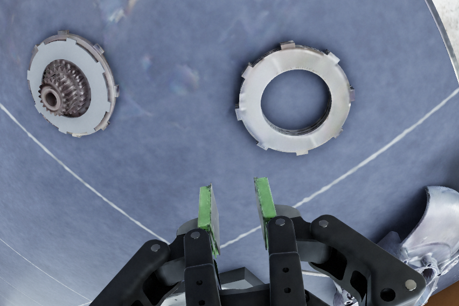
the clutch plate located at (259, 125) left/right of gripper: right
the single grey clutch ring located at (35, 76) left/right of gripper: left
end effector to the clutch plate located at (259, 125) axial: 0.083 metres
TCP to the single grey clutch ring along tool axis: 0.105 metres
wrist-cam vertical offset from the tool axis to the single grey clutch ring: up: 0.066 metres
